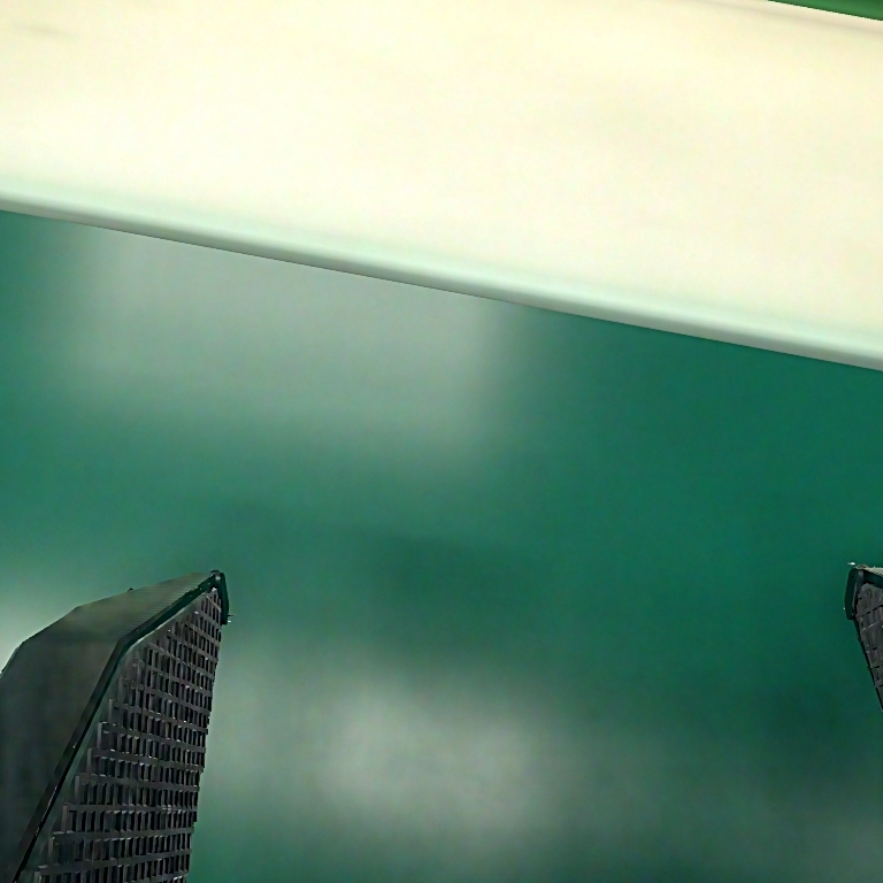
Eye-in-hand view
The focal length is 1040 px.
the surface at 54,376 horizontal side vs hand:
left
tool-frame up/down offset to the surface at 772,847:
down: 4.8 cm
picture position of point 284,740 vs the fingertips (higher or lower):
lower
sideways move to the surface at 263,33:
left: 3.3 cm
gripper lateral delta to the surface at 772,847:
right: 3.5 cm
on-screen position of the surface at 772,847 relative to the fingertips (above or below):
below
